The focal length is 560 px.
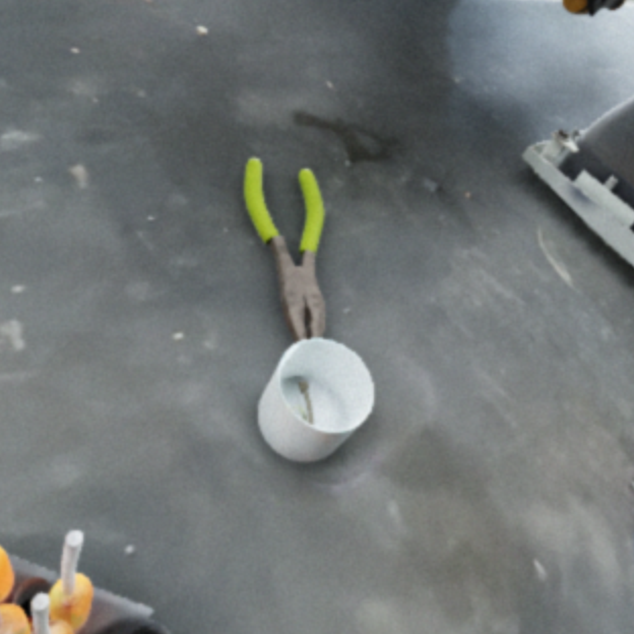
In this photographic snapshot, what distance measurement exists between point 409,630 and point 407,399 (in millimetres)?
120

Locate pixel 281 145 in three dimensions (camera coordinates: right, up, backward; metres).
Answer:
(-0.029, 0.142, -0.437)

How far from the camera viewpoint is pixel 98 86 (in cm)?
40.3

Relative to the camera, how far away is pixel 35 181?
33.9 centimetres

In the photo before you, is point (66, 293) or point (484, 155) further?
point (484, 155)

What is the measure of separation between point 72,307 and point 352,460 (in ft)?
0.57

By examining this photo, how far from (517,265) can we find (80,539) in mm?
403

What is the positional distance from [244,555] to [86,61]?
36.7cm

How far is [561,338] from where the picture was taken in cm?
42.4

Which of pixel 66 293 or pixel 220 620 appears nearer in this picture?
pixel 220 620

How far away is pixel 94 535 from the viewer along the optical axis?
9.97 inches

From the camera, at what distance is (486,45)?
2.234 ft

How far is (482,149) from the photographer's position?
1.762ft

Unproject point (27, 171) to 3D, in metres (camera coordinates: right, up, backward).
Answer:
(-0.180, 0.094, -0.341)

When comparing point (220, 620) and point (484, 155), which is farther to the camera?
point (484, 155)

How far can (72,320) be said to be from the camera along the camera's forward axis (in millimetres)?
300

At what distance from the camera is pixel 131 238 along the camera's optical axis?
1.117ft
